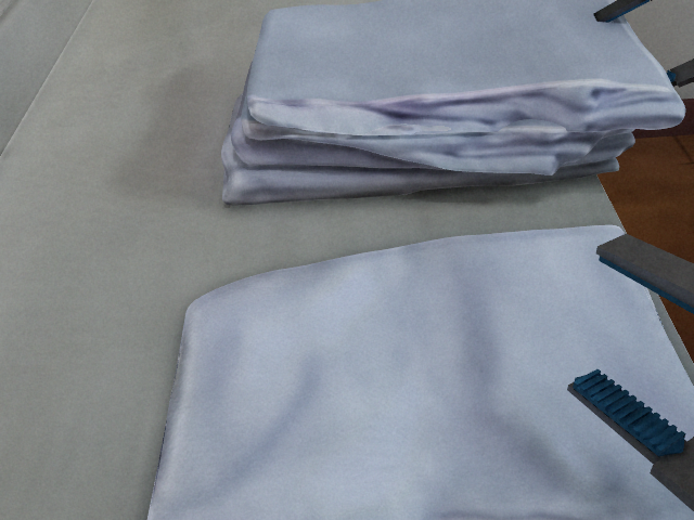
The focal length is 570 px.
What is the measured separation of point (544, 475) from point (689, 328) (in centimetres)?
83.5

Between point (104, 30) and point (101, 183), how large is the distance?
1.129 feet

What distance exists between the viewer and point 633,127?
0.451 metres

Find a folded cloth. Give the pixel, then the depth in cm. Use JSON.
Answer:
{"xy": [350, 63], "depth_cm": 52.8}

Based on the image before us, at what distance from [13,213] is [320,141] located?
1.026 ft

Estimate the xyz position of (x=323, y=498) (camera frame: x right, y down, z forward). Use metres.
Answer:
(-0.014, 0.141, 0.336)

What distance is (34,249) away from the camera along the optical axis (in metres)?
0.515

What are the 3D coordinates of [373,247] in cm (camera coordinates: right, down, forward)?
(2.3, -1.1, 49.3)

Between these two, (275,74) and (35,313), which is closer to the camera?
(35,313)

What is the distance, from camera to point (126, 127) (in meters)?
0.636

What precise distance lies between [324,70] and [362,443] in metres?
0.325

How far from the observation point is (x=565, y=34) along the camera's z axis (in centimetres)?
51.7

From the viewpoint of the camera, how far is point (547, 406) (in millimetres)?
361

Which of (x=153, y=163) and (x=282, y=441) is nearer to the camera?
(x=282, y=441)

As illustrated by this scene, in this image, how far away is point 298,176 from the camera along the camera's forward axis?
1.669ft

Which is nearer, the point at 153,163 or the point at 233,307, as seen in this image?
the point at 233,307

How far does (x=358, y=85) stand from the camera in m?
0.497

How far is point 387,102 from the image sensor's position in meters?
0.480
